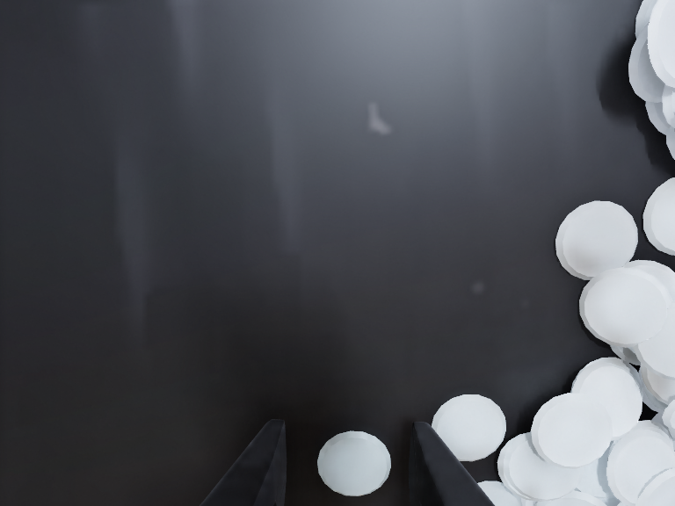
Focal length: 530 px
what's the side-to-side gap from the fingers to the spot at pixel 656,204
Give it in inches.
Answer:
right by 2.3 inches
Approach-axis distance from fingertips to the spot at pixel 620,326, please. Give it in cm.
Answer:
0.8 centimeters
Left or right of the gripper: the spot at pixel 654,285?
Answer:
right
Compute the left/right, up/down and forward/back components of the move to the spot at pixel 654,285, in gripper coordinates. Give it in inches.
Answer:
right by 2.2 inches; up by 1.3 inches; forward by 0.3 inches
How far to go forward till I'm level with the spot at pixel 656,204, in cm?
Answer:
1.7 centimeters
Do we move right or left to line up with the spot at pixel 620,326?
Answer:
right
